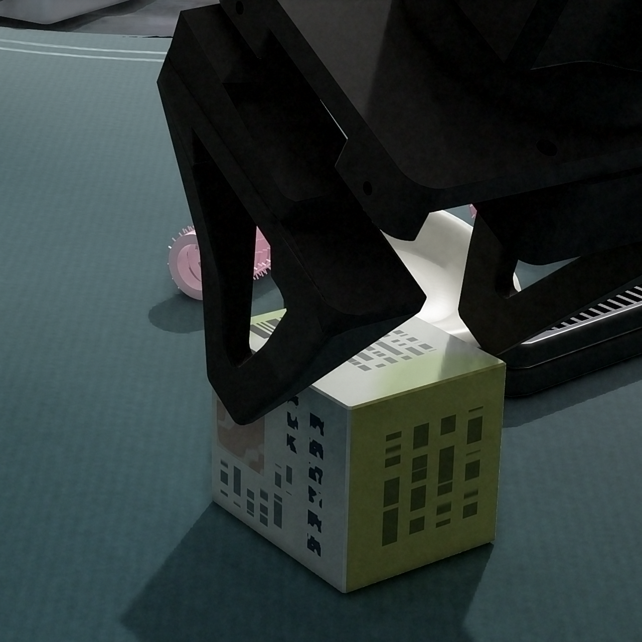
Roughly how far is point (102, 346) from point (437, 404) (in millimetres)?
146

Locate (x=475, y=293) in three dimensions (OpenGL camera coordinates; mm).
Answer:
(35, 6, -445)

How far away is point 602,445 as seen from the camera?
48.9cm

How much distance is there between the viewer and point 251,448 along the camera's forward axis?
0.44 m

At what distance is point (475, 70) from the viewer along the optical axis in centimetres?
33.7

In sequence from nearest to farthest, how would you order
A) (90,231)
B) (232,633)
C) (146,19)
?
(232,633), (90,231), (146,19)

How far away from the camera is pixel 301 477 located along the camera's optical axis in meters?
0.42

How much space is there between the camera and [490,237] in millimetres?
437

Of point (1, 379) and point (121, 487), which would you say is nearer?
point (121, 487)

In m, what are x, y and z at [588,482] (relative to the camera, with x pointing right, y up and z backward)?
(0.064, -0.039, -0.470)

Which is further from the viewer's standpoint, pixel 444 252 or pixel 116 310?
pixel 116 310

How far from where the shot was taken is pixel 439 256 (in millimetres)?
525

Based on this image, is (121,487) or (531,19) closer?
(531,19)

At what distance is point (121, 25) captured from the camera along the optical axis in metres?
0.88

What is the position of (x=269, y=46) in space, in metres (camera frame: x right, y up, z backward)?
(-0.009, 0.048, -0.345)

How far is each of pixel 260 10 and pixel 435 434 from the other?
114 mm

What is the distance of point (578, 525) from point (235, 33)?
15.6cm

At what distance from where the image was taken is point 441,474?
0.42 metres

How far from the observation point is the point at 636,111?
342mm

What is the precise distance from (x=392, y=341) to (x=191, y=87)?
0.10 meters

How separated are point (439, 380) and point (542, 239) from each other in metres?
0.07

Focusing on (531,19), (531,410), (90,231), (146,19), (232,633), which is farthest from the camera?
(146,19)
